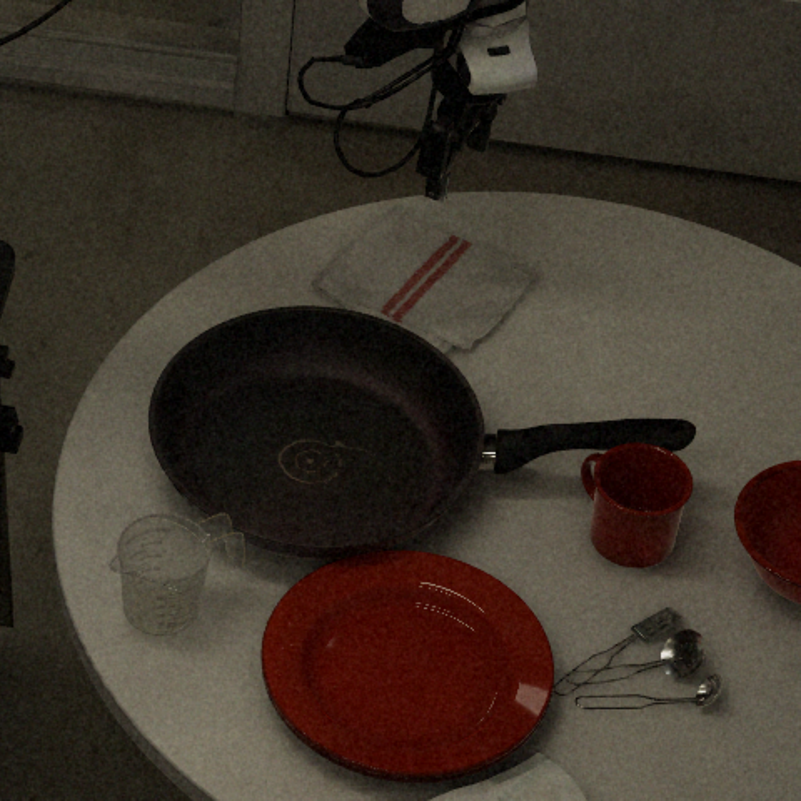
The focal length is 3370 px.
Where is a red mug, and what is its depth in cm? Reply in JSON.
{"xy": [646, 486], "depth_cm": 313.3}
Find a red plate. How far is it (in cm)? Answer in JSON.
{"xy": [401, 681], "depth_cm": 297.1}
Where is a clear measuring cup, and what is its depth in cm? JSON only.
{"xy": [171, 571], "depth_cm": 304.5}
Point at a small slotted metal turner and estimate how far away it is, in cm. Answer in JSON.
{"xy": [643, 636], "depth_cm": 303.8}
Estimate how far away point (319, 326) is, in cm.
324.4
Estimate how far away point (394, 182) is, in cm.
457.4
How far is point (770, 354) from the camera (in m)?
3.313
